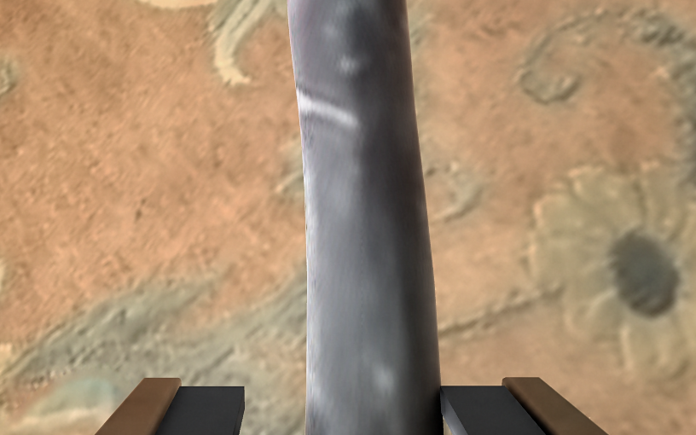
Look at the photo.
If you measured straight from the spot at <443, 168> to the spot at <546, 184> with a ruler, what would you get? Measure in centimeters. 2.4 centimetres
Could you work out the distance between the spot at <54, 192> and the spot at <260, 144>? Measure in centimeters. 6.5 centimetres
whether the spot at <134, 403> is farther from the viewer than the spot at <54, 192> no
Camera distance of the spot at <260, 144>? Measure in centimeters. 17.4 centimetres
Measure the spot at <73, 149> to the spot at <285, 343>, straight line. Measure in centimeters. 9.6 centimetres
Can you tell me which is farther away, the spot at <546, 184> or the spot at <73, 149>? the spot at <73, 149>
If I'm looking through this camera, how far away is the spot at <285, 343>? Measure in centimeters. 14.7 centimetres
What's the z-distance of the spot at <443, 168> from the camera? Measure in centimeters. 15.8 centimetres
